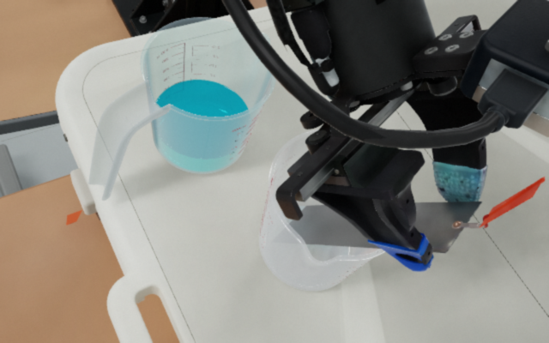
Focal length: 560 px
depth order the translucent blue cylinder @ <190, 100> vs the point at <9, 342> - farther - the point at <9, 342>
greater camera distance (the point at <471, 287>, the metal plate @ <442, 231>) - the point at <471, 287>
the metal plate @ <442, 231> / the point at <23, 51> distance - 623 millimetres
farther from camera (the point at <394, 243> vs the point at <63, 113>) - the point at <63, 113>
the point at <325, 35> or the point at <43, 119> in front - the point at <325, 35>
